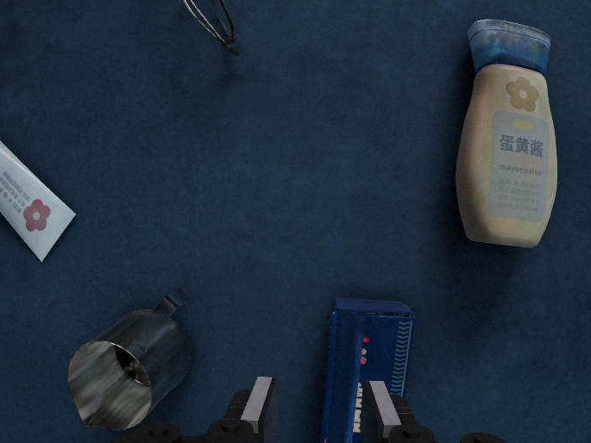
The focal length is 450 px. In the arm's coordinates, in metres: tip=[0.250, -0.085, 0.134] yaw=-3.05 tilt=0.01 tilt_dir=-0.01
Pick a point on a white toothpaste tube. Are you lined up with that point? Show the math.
White toothpaste tube: at (21, 208)
Spot straight below the gripper: (321, 306)
Offset right in the picture ≈ -0.242 m
Offset up in the picture ≈ 0.069 m
Picture right, in the arm's axes = (cos(yaw), sin(yaw)) = (cos(-3.05), sin(-3.05)) = (-0.996, -0.091)
Picture up, in the arm's axes = (-sin(yaw), cos(yaw)) = (0.091, -0.996)
Move = offset right * picture right + offset up * picture up = -0.242 * (-0.996, -0.091) + 0.069 * (0.091, -0.996) = (0.247, -0.047) m
Target = tip + move = (0.250, -0.085) + (0.247, -0.047) = (0.497, -0.132) m
Distance to move = sqrt(0.247^2 + (-0.047)^2) = 0.251 m
Lined up (within 0.02 m)? 0.251 >= 0.02, so no
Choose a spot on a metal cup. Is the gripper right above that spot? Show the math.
Metal cup: at (148, 356)
Spot straight below the gripper: (321, 306)
Offset right in the picture ≈ -0.105 m
Offset up in the picture ≈ -0.022 m
Picture right, in the arm's axes = (cos(yaw), sin(yaw)) = (cos(-3.05), sin(-3.05)) = (-0.996, -0.091)
Picture up, in the arm's axes = (-sin(yaw), cos(yaw)) = (0.091, -0.996)
Move = offset right * picture right + offset up * picture up = -0.105 * (-0.996, -0.091) + (-0.022) * (0.091, -0.996) = (0.103, 0.031) m
Target = tip + move = (0.250, -0.085) + (0.103, 0.031) = (0.353, -0.054) m
Distance to move = sqrt(0.103^2 + 0.031^2) = 0.108 m
Lined up (within 0.02 m)? 0.108 >= 0.02, so no
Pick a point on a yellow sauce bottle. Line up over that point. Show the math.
Yellow sauce bottle: at (502, 205)
Spot straight below the gripper: (321, 306)
Offset right in the picture ≈ 0.111 m
Offset up in the picture ≈ 0.078 m
Picture right, in the arm's axes = (cos(yaw), sin(yaw)) = (cos(-3.05), sin(-3.05)) = (-0.996, -0.091)
Picture up, in the arm's axes = (-sin(yaw), cos(yaw)) = (0.091, -0.996)
Move = offset right * picture right + offset up * picture up = 0.111 * (-0.996, -0.091) + 0.078 * (0.091, -0.996) = (-0.103, -0.088) m
Target = tip + move = (0.250, -0.085) + (-0.103, -0.088) = (0.147, -0.173) m
Distance to move = sqrt((-0.103)^2 + (-0.088)^2) = 0.135 m
Lined up already (within 0.02 m)? 0.135 >= 0.02, so no
